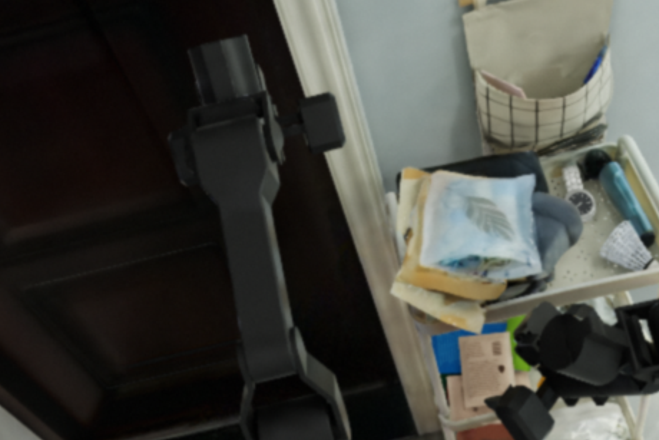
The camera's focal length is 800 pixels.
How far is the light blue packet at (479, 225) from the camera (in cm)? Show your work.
Real size ≈ 14.5 cm
Edges: (421, 223), (534, 227)
Apparent size = √((534 − 421)² + (227 − 223)²) = 113 px
Depth = focal length × real size / apparent size = 800 × 14.5 / 113 = 102.7 cm
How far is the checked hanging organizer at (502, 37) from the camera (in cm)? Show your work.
Real size ≈ 19.3 cm
Edges: (467, 48), (608, 25)
Apparent size = √((608 − 467)² + (48 − 25)²) = 143 px
Depth = focal length × real size / apparent size = 800 × 19.3 / 143 = 108.0 cm
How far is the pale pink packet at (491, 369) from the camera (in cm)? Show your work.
Real size ≈ 8.4 cm
Edges: (461, 372), (512, 367)
Apparent size = √((512 − 461)² + (372 − 367)²) = 51 px
Depth = focal length × real size / apparent size = 800 × 8.4 / 51 = 131.8 cm
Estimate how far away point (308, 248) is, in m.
1.576
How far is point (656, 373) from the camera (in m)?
0.755
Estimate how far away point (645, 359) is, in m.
0.761
